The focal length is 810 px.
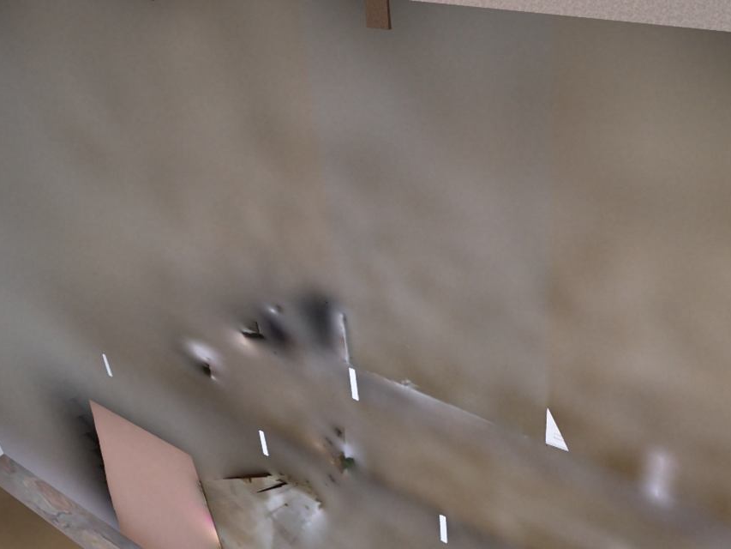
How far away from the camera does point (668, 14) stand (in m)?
1.011

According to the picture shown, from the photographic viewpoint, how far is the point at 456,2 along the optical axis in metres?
1.194

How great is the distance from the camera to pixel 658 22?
1.024m

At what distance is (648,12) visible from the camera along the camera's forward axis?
1026 mm

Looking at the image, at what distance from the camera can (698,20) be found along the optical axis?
3.256 ft

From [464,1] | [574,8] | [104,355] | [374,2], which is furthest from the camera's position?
[104,355]

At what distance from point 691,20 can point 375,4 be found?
60.4 cm

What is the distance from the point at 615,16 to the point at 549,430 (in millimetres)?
939

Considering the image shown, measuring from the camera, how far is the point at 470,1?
3.867 feet

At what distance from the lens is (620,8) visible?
104.6cm

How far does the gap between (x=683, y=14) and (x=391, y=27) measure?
57.8 centimetres

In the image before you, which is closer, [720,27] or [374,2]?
[720,27]

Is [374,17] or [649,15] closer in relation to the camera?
[649,15]

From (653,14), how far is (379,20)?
1.827 feet

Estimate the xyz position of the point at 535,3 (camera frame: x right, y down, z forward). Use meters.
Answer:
(0.234, -0.373, 1.117)

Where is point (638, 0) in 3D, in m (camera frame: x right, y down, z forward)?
(0.346, -0.347, 1.028)

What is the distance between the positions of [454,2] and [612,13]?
24.4 cm

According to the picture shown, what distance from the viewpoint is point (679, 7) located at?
100.0 cm

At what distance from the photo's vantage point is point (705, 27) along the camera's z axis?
991 mm

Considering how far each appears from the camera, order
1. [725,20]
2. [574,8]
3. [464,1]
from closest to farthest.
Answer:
[725,20] → [574,8] → [464,1]

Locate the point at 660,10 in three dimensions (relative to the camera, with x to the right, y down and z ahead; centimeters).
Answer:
(37.0, -33.1, 101.6)

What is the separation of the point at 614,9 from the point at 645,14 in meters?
0.041
